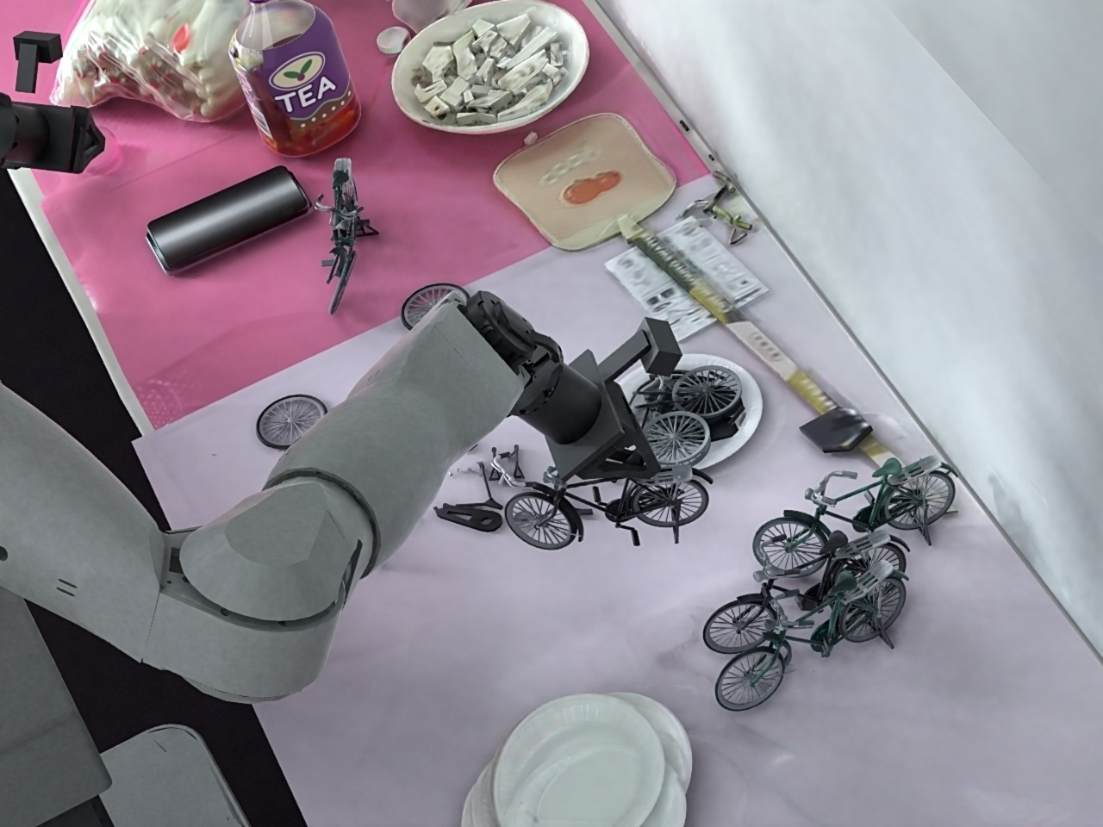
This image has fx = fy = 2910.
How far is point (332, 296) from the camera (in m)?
2.837
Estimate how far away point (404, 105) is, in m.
2.957
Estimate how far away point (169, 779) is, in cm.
309.0
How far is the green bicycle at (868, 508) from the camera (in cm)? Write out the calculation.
Actual span ≈ 17.1 cm
Edges: (760, 527), (954, 494)
Span in the image = √((954 − 760)² + (527 − 494)²) = 197 px
Depth = focal length × actual span ÷ span in the image = 2910 × 17.1 ÷ 197 = 252.6 cm
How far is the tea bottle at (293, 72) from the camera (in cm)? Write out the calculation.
Actual span ≈ 10.8 cm
Edges: (243, 91), (343, 55)
Span in the image = √((343 − 243)² + (91 − 55)²) = 106 px
Depth = focal length × actual span ÷ span in the image = 2910 × 10.8 ÷ 106 = 296.5 cm
